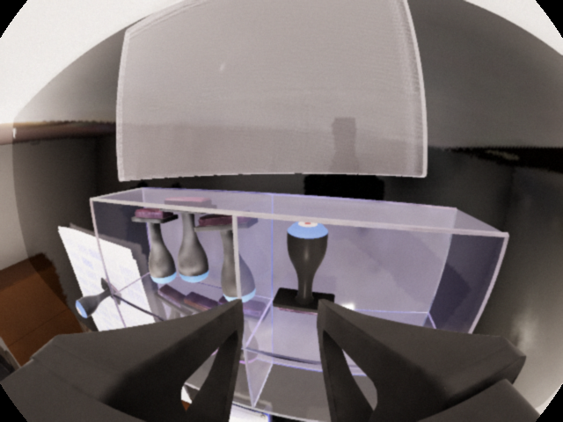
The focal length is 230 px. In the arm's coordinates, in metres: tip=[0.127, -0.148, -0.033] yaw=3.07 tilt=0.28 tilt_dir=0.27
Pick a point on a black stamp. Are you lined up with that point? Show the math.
Black stamp: at (303, 243)
Where the gripper would land: (298, 271)
Gap right in the image ≈ 0.004 m
Gap up in the image ≈ 0.020 m
Image right, in the arm's axes = (cos(yaw), sin(yaw)) = (cos(3.07), sin(3.07)) = (-0.997, 0.072)
Image up, in the arm's axes = (-sin(yaw), cos(yaw)) = (-0.072, -0.997)
Move = gap right × image right + gap up × image up = 0.004 × (-0.997, 0.072) + 0.020 × (-0.072, -0.997) = (-0.005, -0.020) m
Goal = tip + move = (0.127, -0.148) + (-0.005, -0.020) = (0.122, -0.168) m
Distance to move = √((-0.005)² + (-0.020)²) = 0.021 m
Lined up (within 0.02 m)? 0.021 ≥ 0.02, so no
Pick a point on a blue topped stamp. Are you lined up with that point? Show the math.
Blue topped stamp: at (193, 265)
Where the gripper would land: (298, 271)
Gap right in the image ≈ -0.071 m
Gap up in the image ≈ -0.005 m, ignoring height (the point only appears above the landing spot because of the viewpoint)
Image right, in the arm's axes = (cos(yaw), sin(yaw)) = (cos(3.07), sin(3.07)) = (-0.997, 0.072)
Image up, in the arm's axes = (-sin(yaw), cos(yaw)) = (-0.072, -0.997)
Move = gap right × image right + gap up × image up = -0.071 × (-0.997, 0.072) + (-0.005) × (-0.072, -0.997) = (0.071, 0.000) m
Goal = tip + move = (0.127, -0.148) + (0.071, 0.000) = (0.198, -0.148) m
Distance to move = √(0.071² + 0.000²) = 0.071 m
Lined up (within 0.02 m)? 0.071 ≥ 0.02, so no
